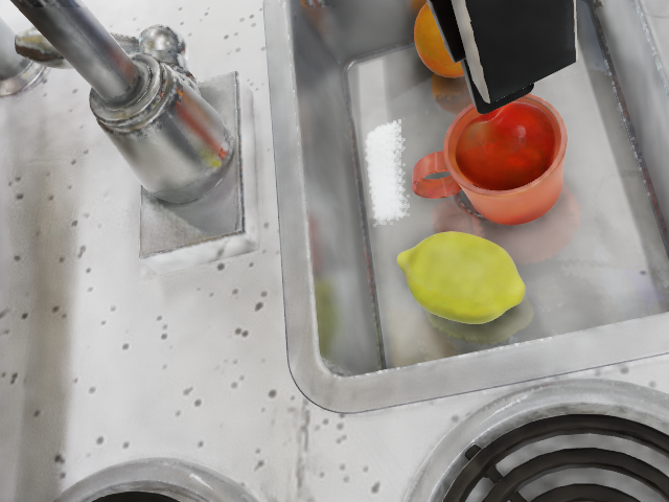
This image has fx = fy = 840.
For pixel <429, 303> versus the faucet located at <109, 80>, the deeper object is pixel <429, 303>.
Pixel <557, 238> lies at roughly 40.5 centimeters from the camera.
The Euclidean distance from the faucet located at <109, 80> to pixel <587, 418> measures 21.3 centimeters.
The estimated depth of pixel <181, 43> from the camera is 38.4 centimeters.
The camera sees pixel <354, 101> at a depth of 48.0 centimeters.
In camera coordinates, pixel <642, 458> has a depth of 28.3 centimeters.
The camera is separated from pixel <587, 418> by 28.2 centimeters.
